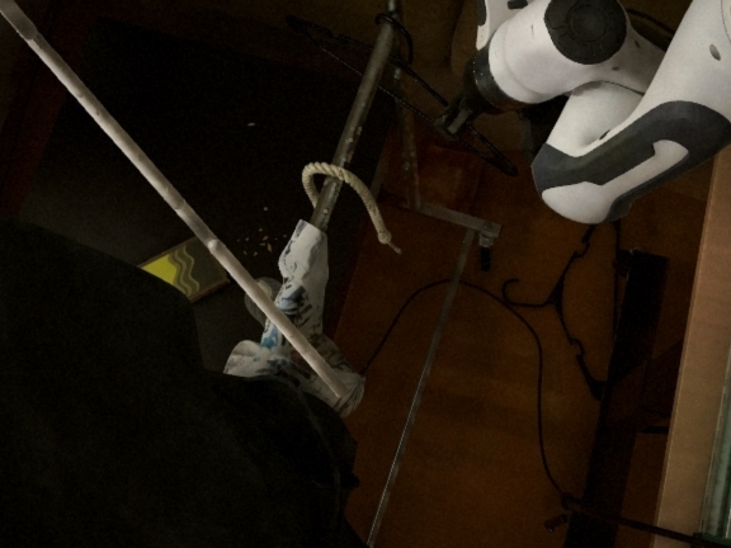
| Euclidean the white rope at <312, 192>–the clothes rack at <397, 202> | 0.71 metres |
| point-to-point distance the hanger at <557, 303>–the spot at pixel <9, 117> | 1.29 metres |
| distance camera to the spot at pixel <400, 518> | 1.85 metres |
| est. distance the spot at pixel <400, 518> to the spot at pixel <698, 417> | 0.84 metres |
| measured depth of the hanger at <557, 303> | 1.93 metres |
| the white rope at <312, 192> depth estimate | 1.18 metres |
